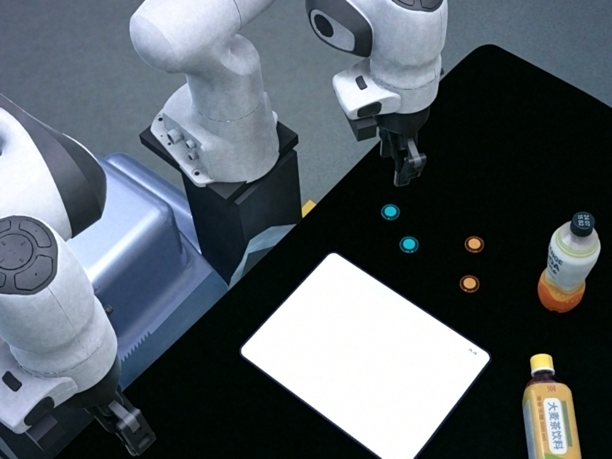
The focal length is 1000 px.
- depth of the black capped drink bottle seen at [572, 262] relative to pixel [71, 291], how much more
In m, please. Digits only.
= 0.5
- Distance of the yellow capped drink bottle seen at [544, 397] from the lens, in m? Digits only.
= 1.3
- Give me the range from the camera to the whiteboard seen at [401, 404]. In m, please. Digits only.
= 1.4
- Looking at this photo, what's the depth of pixel [449, 184], in m? Digits only.
= 1.6
- Please compute the straight-line distance between pixel [469, 126] and the yellow capped drink bottle seen at [544, 397]. In m, please. Digits only.
= 0.5
